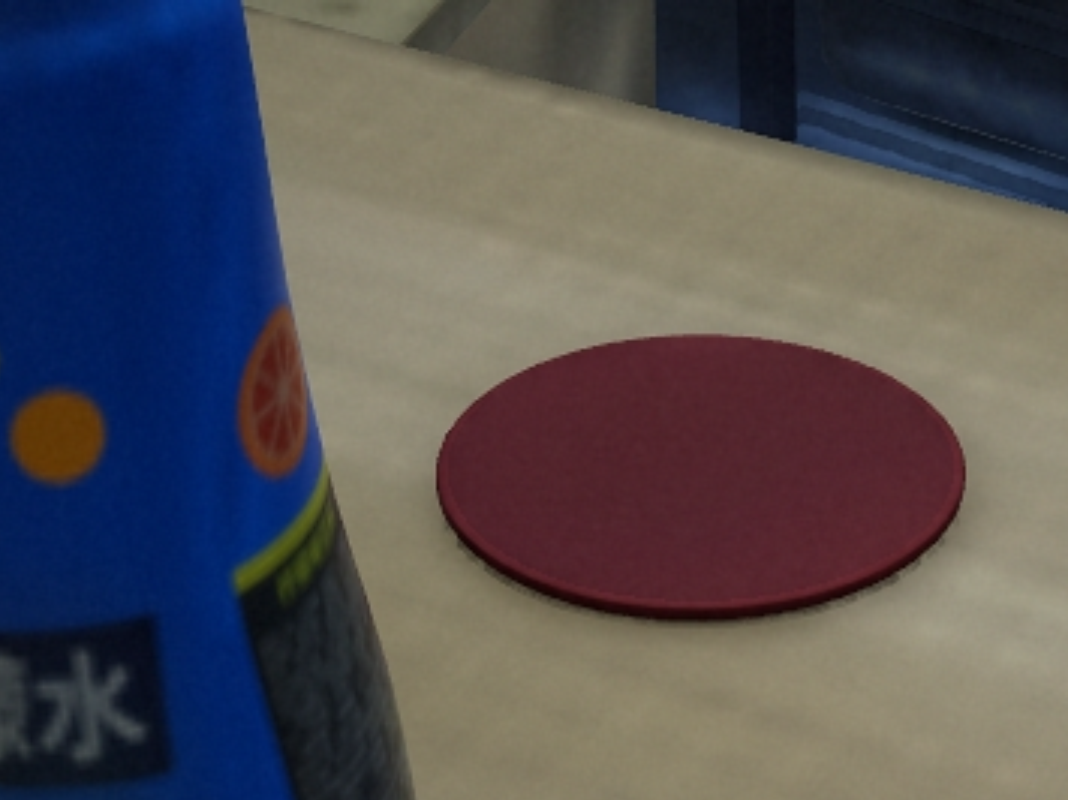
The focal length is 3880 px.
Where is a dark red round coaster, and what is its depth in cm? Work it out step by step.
Position in the image: (624, 485)
Endpoints: (436, 476), (964, 476)
Span in pixels = 964 - 436 = 528 px
True span ≈ 9.0 cm
Distance from the camera = focal length · true span / span in pixels = 3880 · 9.0 / 528 = 66.1 cm
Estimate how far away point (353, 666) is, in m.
0.43
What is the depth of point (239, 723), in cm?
41.0
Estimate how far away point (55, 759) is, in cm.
40.3
